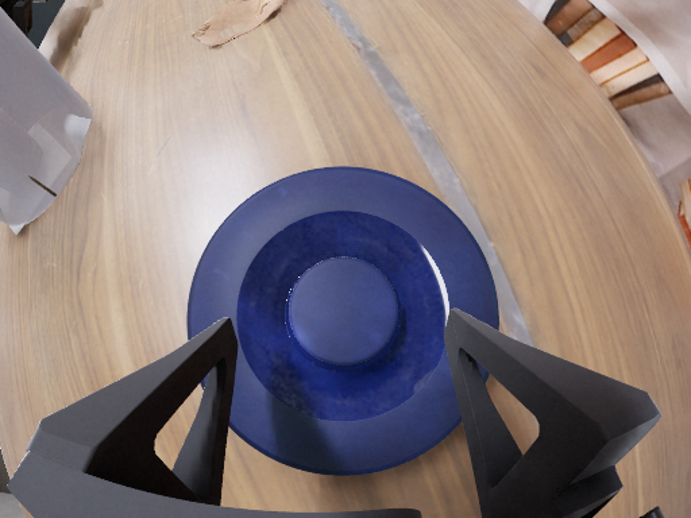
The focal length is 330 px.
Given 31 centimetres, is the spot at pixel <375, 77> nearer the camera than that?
yes
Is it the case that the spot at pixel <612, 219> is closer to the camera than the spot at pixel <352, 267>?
no
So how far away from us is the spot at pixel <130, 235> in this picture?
20.9 centimetres
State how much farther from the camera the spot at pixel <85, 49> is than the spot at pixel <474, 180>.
6.3 centimetres
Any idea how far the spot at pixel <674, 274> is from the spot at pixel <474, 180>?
23.8 centimetres
